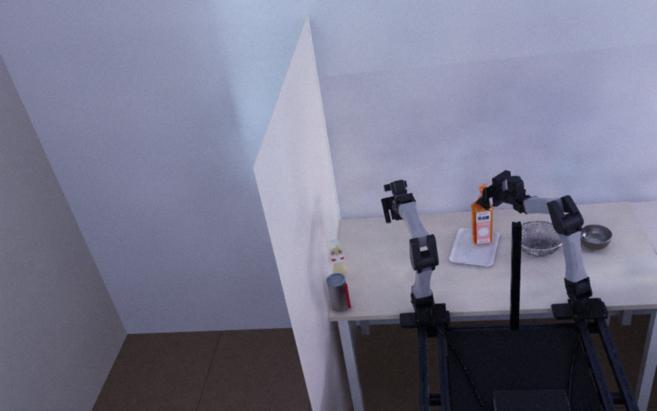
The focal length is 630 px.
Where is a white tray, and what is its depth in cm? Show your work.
Pixel: (487, 254)
Opposite edges: (453, 244), (495, 249)
Apparent size = sqrt((495 - 453)^2 + (249 - 244)^2) = 42 px
Physical size: about 19.0 cm
Depth = focal length * physical size / apparent size = 630 * 19.0 / 42 = 285.0 cm
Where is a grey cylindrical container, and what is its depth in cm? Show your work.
Pixel: (334, 284)
Opposite edges: (334, 273), (342, 311)
Apparent size = sqrt((342 - 334)^2 + (311 - 273)^2) = 39 px
Physical size: about 16.7 cm
Depth = focal length * physical size / apparent size = 630 * 16.7 / 39 = 269.8 cm
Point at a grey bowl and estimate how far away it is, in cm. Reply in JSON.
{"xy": [589, 239], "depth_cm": 278.3}
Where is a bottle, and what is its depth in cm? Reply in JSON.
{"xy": [338, 252], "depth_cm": 276.5}
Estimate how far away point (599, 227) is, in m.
2.798
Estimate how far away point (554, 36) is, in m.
2.590
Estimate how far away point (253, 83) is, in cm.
282.6
